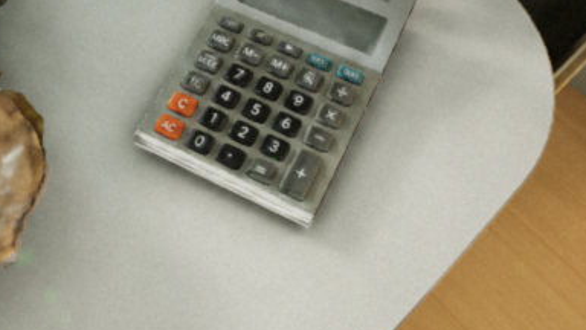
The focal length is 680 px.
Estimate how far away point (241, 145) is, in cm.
34.6
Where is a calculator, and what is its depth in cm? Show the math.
Location: (302, 109)
Edge pixels: (200, 28), (366, 109)
Size in the image = sqrt((366 - 200)^2 + (109 - 28)^2) = 185 px
True size ≈ 10.1 cm
Depth = focal length * true size / size in the image = 680 * 10.1 / 185 = 37.1 cm
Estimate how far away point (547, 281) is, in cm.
104.8
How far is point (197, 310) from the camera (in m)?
0.322
